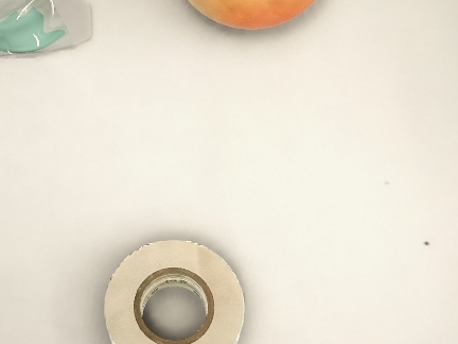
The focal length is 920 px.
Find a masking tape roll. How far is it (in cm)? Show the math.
Position in the image: (180, 267)
Edges: (103, 313), (243, 313)
Span in pixels = 243 − 103 = 140 px
Real span ≈ 5.4 cm
Depth = focal length × real span ÷ span in pixels = 920 × 5.4 ÷ 140 = 35.5 cm
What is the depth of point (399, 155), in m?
0.40
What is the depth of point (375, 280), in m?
0.38
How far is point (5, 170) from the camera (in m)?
0.40
